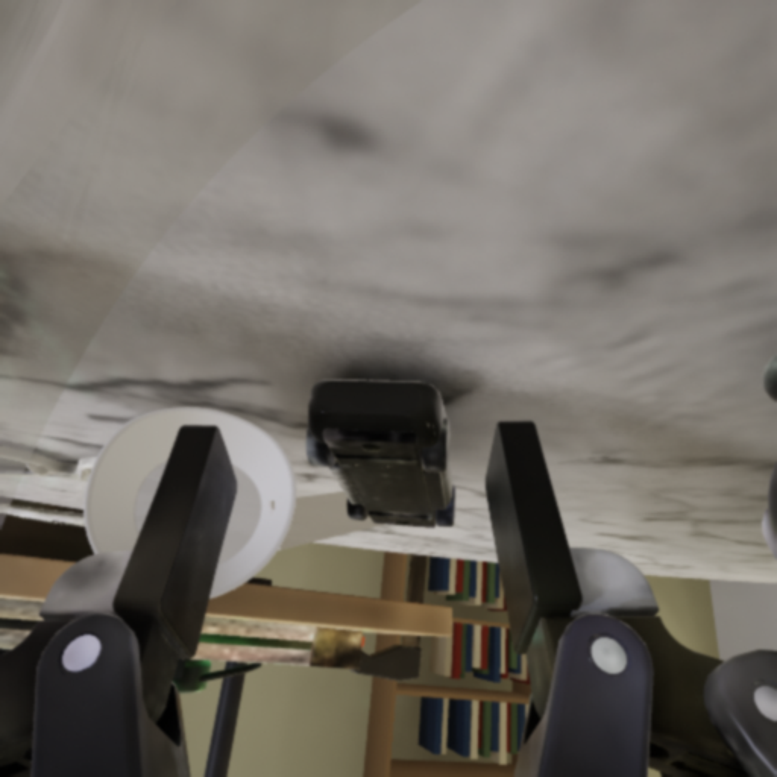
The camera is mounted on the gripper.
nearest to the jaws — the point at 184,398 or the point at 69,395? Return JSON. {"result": "point at 184,398"}
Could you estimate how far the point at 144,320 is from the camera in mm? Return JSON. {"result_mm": 101}
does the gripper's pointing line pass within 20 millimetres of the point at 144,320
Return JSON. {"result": false}
